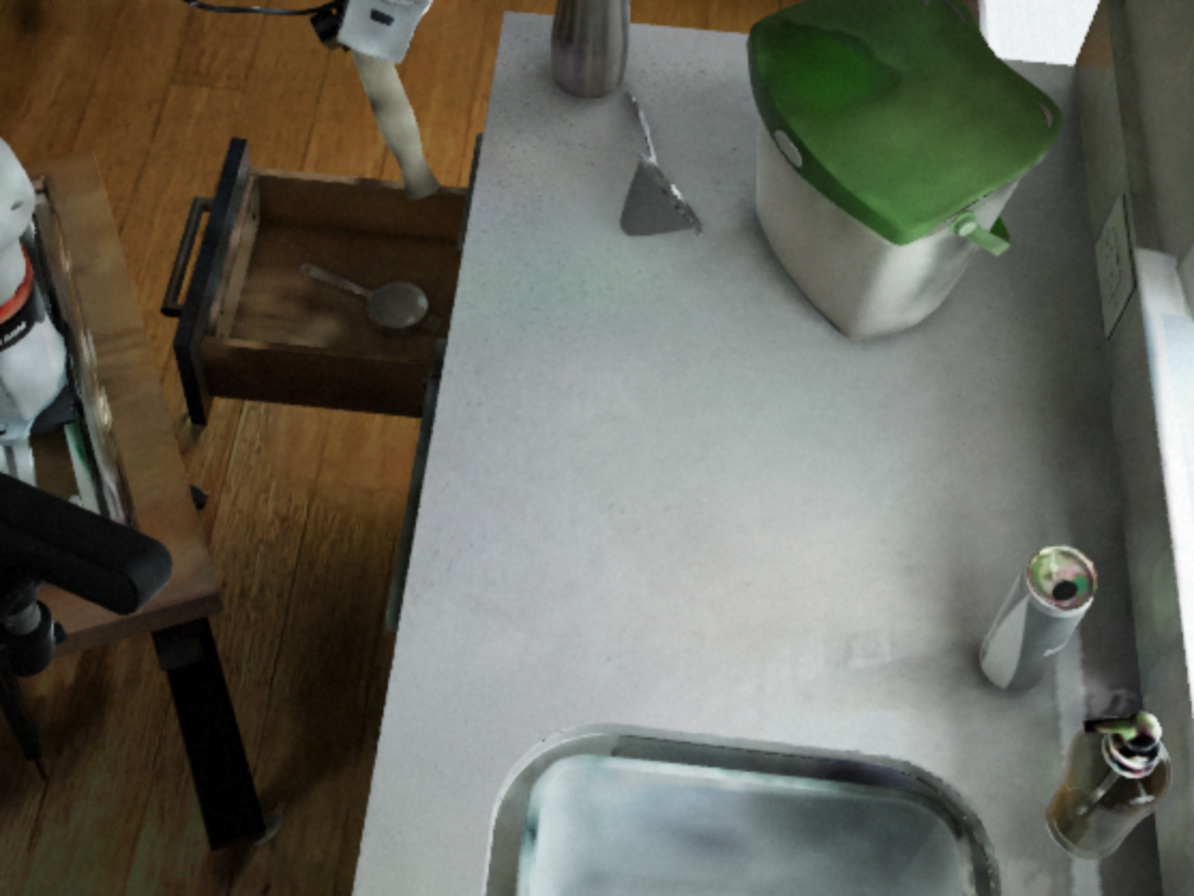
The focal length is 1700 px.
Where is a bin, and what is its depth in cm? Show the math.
Position in the image: (877, 251)
Edges: (772, 12), (975, 254)
Apparent size = sqrt((975 - 772)**2 + (254 - 12)**2) = 316 px
Physical size ~ 28.8 cm
Distance = focal length * physical size / apparent size = 1700 * 28.8 / 316 = 154.9 cm
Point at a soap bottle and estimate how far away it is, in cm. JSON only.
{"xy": [1122, 764], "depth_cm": 122.5}
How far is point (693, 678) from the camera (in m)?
1.422
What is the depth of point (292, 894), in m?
2.230
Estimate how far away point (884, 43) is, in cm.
154.4
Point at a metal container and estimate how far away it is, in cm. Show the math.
Position in the image: (579, 73)
Edges: (555, 12), (630, 18)
Apparent size = sqrt((630 - 555)**2 + (18 - 12)**2) = 75 px
Physical size ~ 7.7 cm
Distance = focal length * physical size / apparent size = 1700 * 7.7 / 75 = 174.5 cm
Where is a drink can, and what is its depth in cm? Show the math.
Position in the image: (1034, 633)
Edges: (1007, 600), (1069, 637)
Apparent size = sqrt((1069 - 1007)**2 + (637 - 600)**2) = 72 px
Physical size ~ 5.5 cm
Distance = focal length * physical size / apparent size = 1700 * 5.5 / 72 = 129.9 cm
